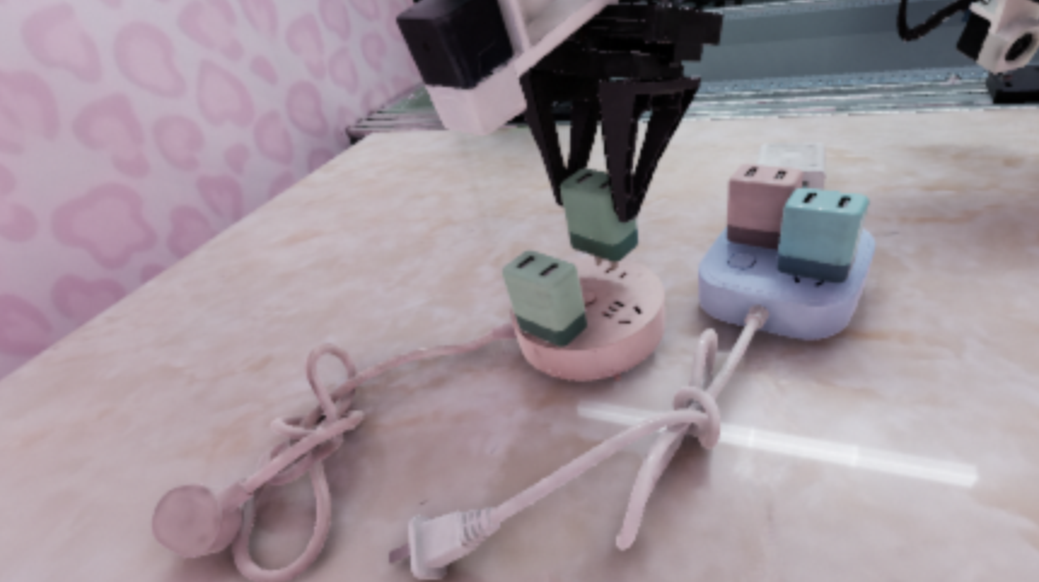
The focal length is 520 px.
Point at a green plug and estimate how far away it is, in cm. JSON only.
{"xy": [585, 211], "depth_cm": 31.1}
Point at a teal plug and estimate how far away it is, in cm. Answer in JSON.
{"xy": [810, 233], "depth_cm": 29.6}
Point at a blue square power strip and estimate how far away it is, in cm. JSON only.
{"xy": [733, 283], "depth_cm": 32.5}
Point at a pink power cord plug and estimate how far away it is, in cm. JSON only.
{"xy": [184, 530], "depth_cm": 26.0}
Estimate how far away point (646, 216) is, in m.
0.466
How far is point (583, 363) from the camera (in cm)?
31.3
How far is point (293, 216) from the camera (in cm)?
59.3
